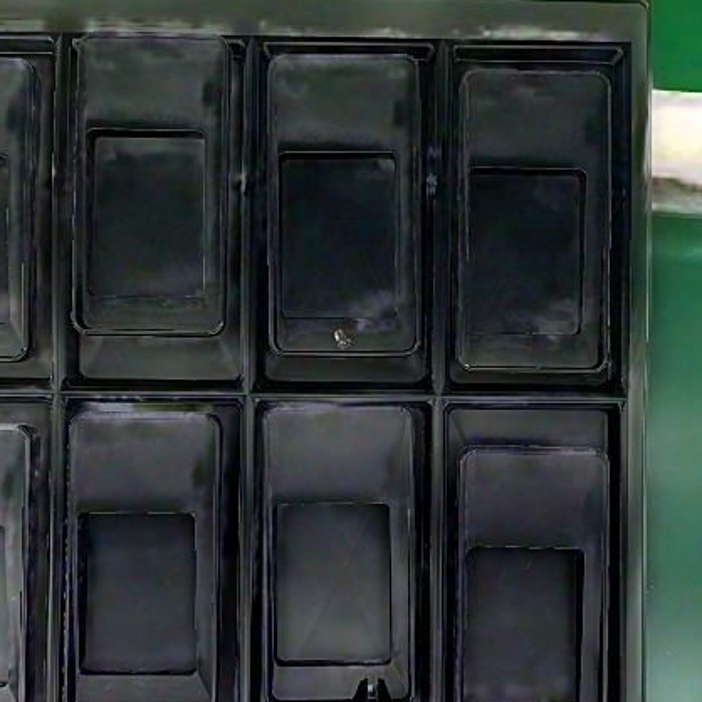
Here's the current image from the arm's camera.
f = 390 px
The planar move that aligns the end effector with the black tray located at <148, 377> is 3.4 inches to the left and 4.1 inches up.
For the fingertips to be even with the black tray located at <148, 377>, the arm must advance 0.4 inches.
